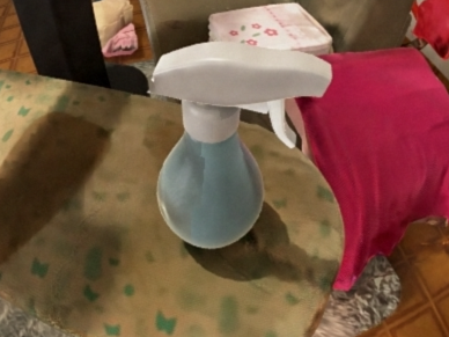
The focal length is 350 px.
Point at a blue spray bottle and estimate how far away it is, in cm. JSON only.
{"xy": [216, 213], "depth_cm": 21.9}
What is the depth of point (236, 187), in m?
0.217
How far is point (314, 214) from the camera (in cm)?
30.8
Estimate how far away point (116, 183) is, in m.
0.307
